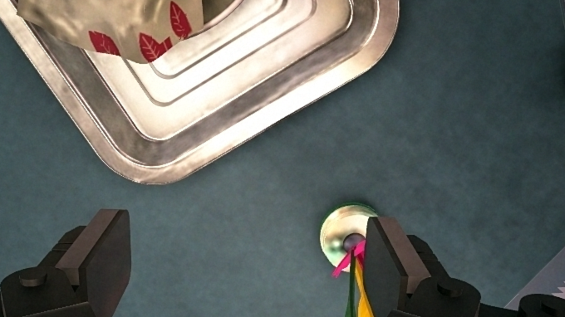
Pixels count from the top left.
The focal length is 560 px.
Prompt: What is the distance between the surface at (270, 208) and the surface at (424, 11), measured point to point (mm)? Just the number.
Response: 141

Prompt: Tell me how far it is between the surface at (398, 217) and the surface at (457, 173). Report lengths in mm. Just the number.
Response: 43

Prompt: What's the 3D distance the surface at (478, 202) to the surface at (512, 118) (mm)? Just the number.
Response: 53

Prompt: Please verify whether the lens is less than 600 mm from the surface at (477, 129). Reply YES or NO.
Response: YES

